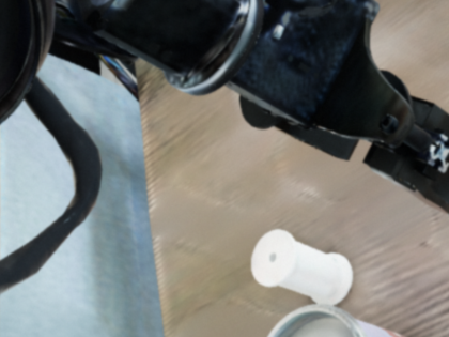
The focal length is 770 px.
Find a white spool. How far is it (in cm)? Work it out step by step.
Location: (309, 272)
Endpoints: (254, 249), (348, 290)
Size in the image = √((348 - 254)² + (290 - 249)²) = 103 px
Real size ≈ 5.7 cm
Distance = focal length × real size / size in the image = 770 × 5.7 / 103 = 42.6 cm
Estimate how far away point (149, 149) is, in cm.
59.6
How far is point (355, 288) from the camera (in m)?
0.420
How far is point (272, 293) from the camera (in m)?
0.461
